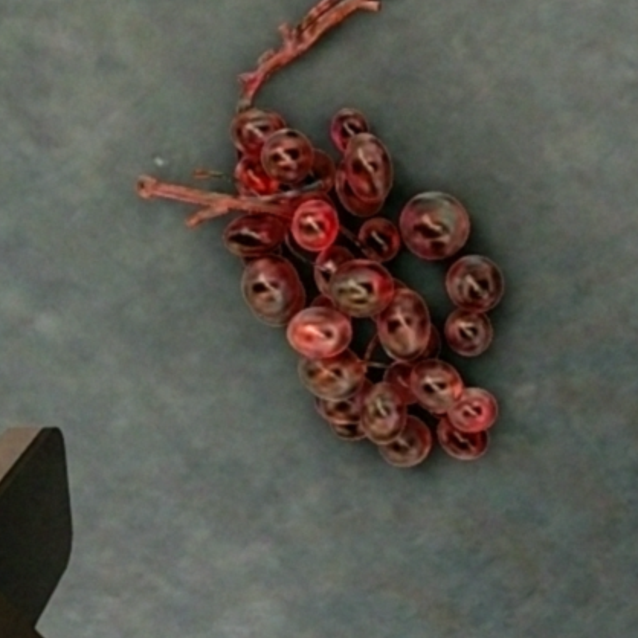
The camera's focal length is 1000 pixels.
Prompt: In this picture, how far from the camera is the spot at (589, 592)?
A. 8 cm
B. 36 cm
C. 4 cm
D. 17 cm
Response: B

Prompt: In this picture, how far from the camera is the spot at (367, 328)?
A. 34 cm
B. 11 cm
C. 20 cm
D. 59 cm
Response: A

Prompt: In this picture, how far from the camera is the spot at (151, 243)?
A. 66 cm
B. 34 cm
Response: B

Prompt: In this picture, how far from the camera is the spot at (380, 490)?
A. 36 cm
B. 73 cm
Response: A

Prompt: In this picture, how far from the camera is the spot at (232, 25)?
A. 55 cm
B. 97 cm
C. 32 cm
Response: C

Prompt: In this picture, how far from the camera is the spot at (220, 104)?
A. 32 cm
B. 47 cm
Response: A

